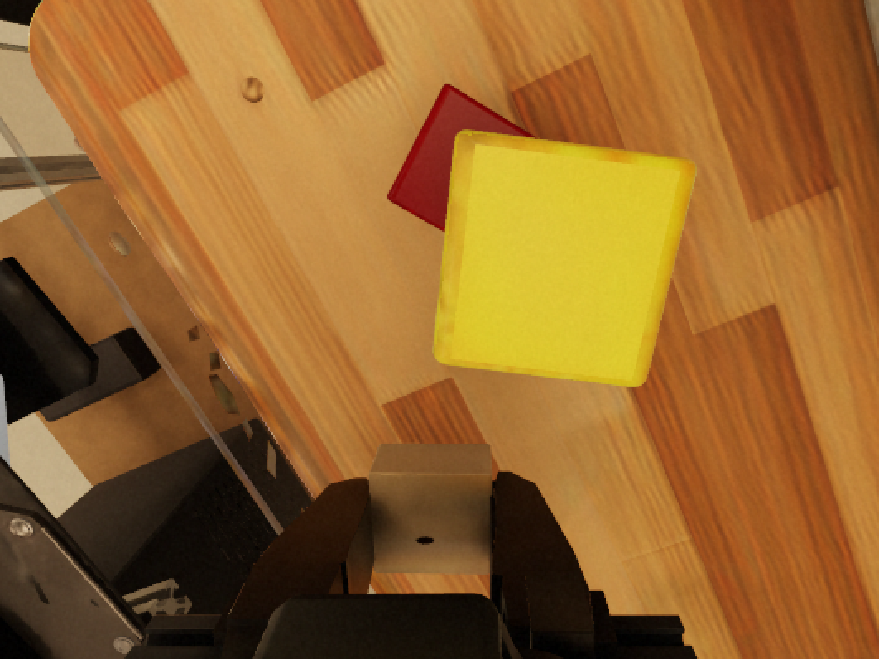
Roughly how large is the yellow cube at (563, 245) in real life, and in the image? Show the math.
Real span ≈ 2.9 cm
Endpoints: (547, 377), (576, 144)
Apparent span = sqrt((576 - 547)^2 + (377 - 144)^2) = 235 px
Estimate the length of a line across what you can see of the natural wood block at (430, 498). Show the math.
Real span ≈ 3.2 cm
Endpoints: (430, 443), (430, 572)
Apparent span = 572 - 443 = 129 px
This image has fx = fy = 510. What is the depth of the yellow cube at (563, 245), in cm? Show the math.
Distance from the camera = focal length * real span / apparent span = 510 * 2.9 / 235 = 6.3 cm
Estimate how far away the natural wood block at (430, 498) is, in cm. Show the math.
Distance from the camera = focal length * real span / apparent span = 510 * 3.2 / 129 = 12.7 cm
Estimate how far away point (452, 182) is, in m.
0.061
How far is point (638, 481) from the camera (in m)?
0.208
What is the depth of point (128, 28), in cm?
16.4
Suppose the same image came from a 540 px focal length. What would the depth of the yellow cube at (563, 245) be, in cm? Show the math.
Distance from the camera = focal length * real span / apparent span = 540 * 2.9 / 235 = 6.7 cm
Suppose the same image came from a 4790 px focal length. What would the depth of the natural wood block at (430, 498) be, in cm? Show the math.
Distance from the camera = focal length * real span / apparent span = 4790 * 3.2 / 129 = 118.8 cm
